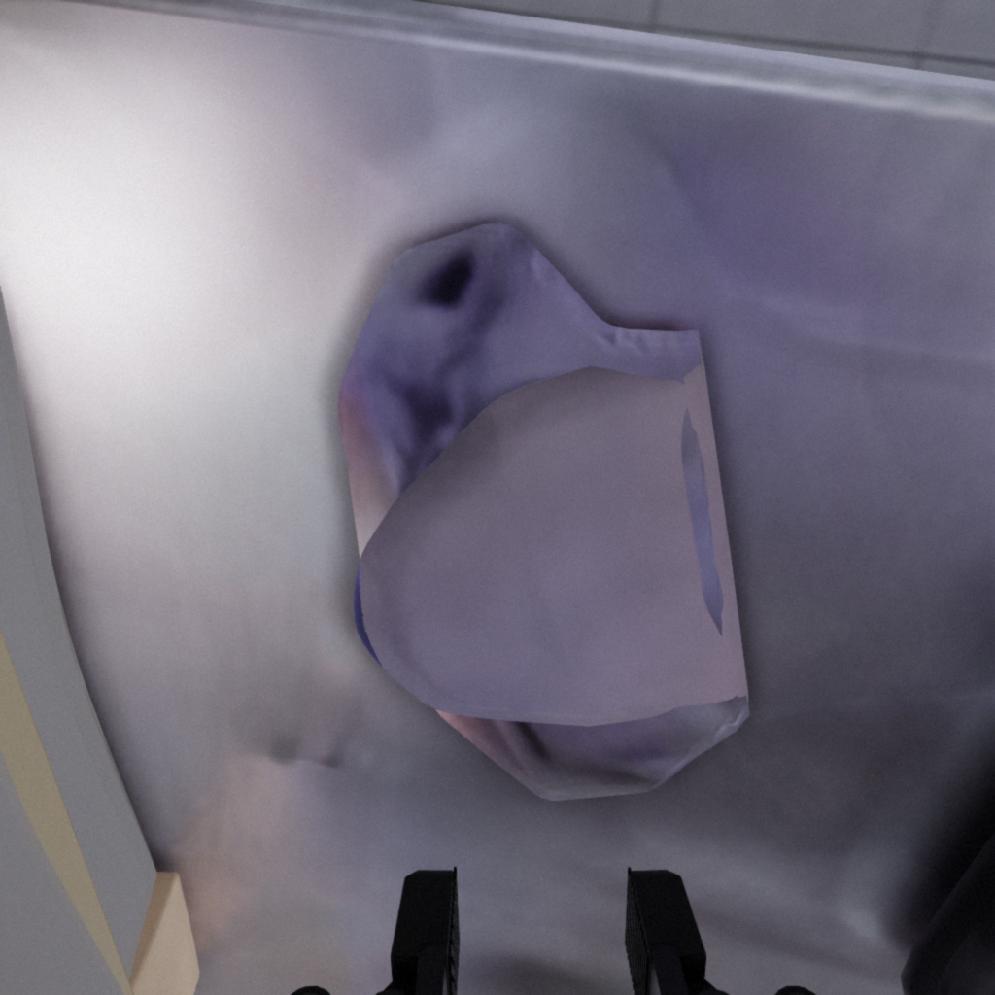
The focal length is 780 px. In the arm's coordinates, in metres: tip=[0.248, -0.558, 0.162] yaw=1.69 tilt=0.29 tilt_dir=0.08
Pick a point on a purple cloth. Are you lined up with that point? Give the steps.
Purple cloth: pixel (609, 616)
Spot straight below the gripper: (532, 627)
Gap right in the image ≈ 0.018 m
Gap up in the image ≈ 0.002 m
Image right, in the arm's axes = (cos(yaw), sin(yaw)) = (cos(1.69), sin(1.69)) = (-0.119, 0.993)
Image up, in the arm's axes = (-sin(yaw), cos(yaw)) = (-0.993, -0.119)
Move = gap right * image right + gap up * image up = 0.018 * (-0.119, 0.993) + 0.002 * (-0.993, -0.119) = (-0.004, 0.018) m
Target = tip + move = (0.248, -0.558) + (-0.004, 0.018) = (0.244, -0.540) m
Length of the move = sqrt((-0.004)^2 + 0.018^2) = 0.018 m
Lined up (within 0.02 m)? 0.018 < 0.02, so yes
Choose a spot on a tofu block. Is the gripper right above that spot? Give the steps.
Tofu block: pixel (176, 962)
Spot straight below the gripper: (532, 627)
Gap right in the image ≈ -0.125 m
Gap up in the image ≈ -0.163 m
Image right, in the arm's axes = (cos(yaw), sin(yaw)) = (cos(1.69), sin(1.69)) = (-0.119, 0.993)
Image up, in the arm's axes = (-sin(yaw), cos(yaw)) = (-0.993, -0.119)
Move = gap right * image right + gap up * image up = -0.125 * (-0.119, 0.993) + (-0.163) * (-0.993, -0.119) = (0.177, -0.105) m
Target = tip + move = (0.248, -0.558) + (0.177, -0.105) = (0.425, -0.663) m
Length of the move = sqrt(0.177^2 + (-0.105)^2) = 0.206 m
Lined up (within 0.02 m)? 0.206 >= 0.02, so no
